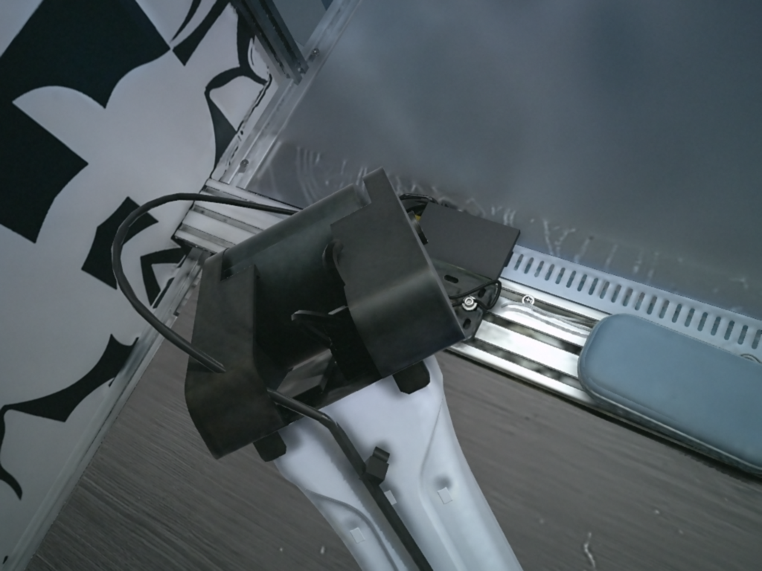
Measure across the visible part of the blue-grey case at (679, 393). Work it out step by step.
Actual size ≈ 8.4 cm
Endpoints: (662, 431), (704, 341)
Apparent size = sqrt((704 - 662)^2 + (431 - 341)^2) = 99 px
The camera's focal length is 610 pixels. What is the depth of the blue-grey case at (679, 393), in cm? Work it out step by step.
Depth = focal length * actual size / apparent size = 610 * 8.4 / 99 = 51.8 cm
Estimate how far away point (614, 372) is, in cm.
51.5
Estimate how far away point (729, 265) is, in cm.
56.2
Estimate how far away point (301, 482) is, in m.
0.201
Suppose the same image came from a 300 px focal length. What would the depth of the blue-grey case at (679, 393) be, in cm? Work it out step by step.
Depth = focal length * actual size / apparent size = 300 * 8.4 / 99 = 25.5 cm
